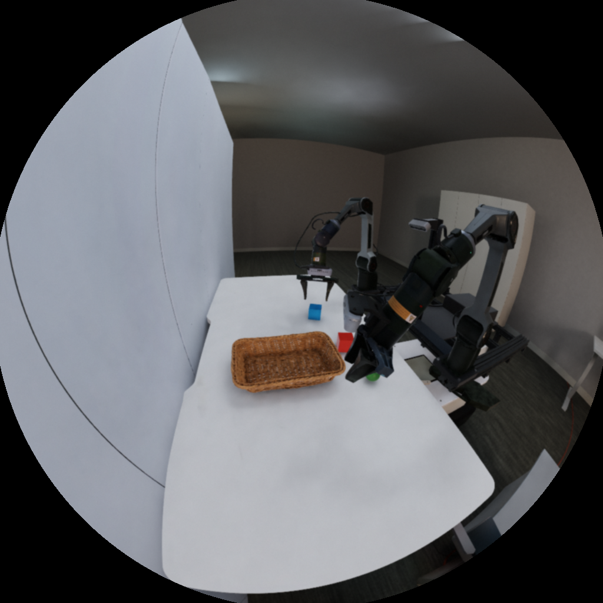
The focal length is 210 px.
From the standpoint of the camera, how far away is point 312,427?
0.430m

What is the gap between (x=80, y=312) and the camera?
0.515ft

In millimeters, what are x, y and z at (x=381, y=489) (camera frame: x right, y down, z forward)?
(158, 369, 281)

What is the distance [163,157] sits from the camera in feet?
1.228

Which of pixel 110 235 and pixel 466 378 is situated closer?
pixel 110 235

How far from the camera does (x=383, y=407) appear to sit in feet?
1.564

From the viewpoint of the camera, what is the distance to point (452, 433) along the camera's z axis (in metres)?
0.369

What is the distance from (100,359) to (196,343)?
1.744ft

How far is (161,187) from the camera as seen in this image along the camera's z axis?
39.7cm

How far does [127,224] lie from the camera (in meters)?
0.265

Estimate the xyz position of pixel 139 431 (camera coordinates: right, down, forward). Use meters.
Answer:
(-0.277, 0.221, 0.239)

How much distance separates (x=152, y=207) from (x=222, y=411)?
0.511 metres

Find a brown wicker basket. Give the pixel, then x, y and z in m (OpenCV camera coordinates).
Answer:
[240,369], at (-0.168, 0.187, 0.548)

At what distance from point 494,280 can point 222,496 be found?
732 millimetres

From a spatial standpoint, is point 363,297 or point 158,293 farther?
point 158,293

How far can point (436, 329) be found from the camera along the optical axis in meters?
0.747

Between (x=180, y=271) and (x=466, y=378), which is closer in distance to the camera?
(x=466, y=378)

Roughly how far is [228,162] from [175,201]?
47.16 inches
